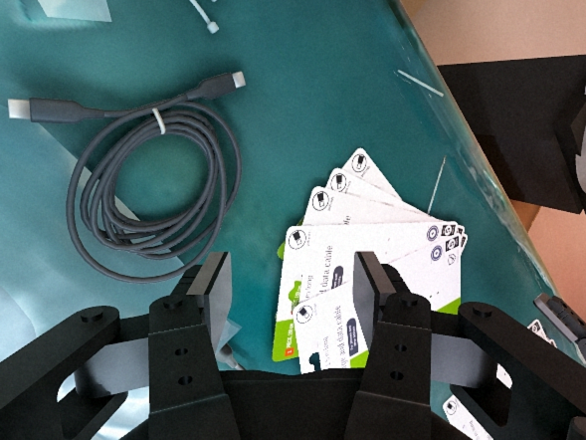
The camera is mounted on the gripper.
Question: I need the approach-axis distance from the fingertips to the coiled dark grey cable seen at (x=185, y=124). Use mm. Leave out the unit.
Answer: 86

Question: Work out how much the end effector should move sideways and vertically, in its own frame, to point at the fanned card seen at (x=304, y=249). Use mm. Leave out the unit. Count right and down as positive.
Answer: 8, 37

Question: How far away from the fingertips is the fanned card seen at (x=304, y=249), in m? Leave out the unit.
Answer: 0.133

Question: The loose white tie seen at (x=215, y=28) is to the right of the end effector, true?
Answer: no

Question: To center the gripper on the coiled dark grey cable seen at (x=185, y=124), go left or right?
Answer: left

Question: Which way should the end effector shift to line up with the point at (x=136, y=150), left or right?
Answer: left

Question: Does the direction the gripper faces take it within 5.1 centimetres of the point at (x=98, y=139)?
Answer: no

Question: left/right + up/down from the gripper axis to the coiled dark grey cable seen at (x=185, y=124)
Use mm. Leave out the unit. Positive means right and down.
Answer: -57, -51

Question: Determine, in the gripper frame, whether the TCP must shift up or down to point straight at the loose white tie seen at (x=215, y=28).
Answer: up

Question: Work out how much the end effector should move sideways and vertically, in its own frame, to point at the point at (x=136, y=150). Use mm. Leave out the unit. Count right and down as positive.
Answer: -83, -38

